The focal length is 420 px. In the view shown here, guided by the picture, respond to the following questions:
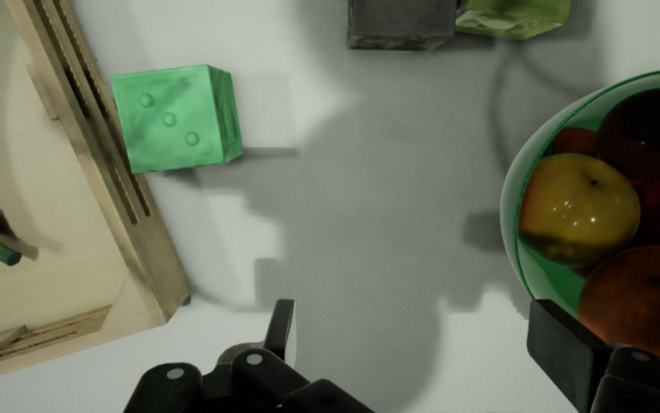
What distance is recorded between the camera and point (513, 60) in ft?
0.911

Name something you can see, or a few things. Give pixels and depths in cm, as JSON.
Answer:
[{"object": "green cube", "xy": [157, 108], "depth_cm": 23.2}, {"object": "yellow fruit", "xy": [601, 220], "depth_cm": 19.9}]

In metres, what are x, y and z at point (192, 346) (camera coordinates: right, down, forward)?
(-0.104, 0.106, 0.322)

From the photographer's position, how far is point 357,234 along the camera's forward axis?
0.994ft

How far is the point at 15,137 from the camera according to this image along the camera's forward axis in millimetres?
281

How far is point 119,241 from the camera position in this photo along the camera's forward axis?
0.810 feet

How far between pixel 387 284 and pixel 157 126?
188 millimetres

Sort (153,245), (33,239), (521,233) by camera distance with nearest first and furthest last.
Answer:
(521,233) < (153,245) < (33,239)

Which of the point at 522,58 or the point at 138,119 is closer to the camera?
the point at 138,119

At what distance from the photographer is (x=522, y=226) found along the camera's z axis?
0.225 m

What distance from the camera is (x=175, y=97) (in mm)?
230

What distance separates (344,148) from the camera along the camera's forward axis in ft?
0.950

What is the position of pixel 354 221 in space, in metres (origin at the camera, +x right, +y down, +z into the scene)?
(0.017, 0.011, 0.301)

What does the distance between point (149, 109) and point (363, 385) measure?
9.85 inches

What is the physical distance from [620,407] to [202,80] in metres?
0.220

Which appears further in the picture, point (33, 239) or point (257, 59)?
point (33, 239)

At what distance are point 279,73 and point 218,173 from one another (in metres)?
0.079

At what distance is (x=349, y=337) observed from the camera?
321mm
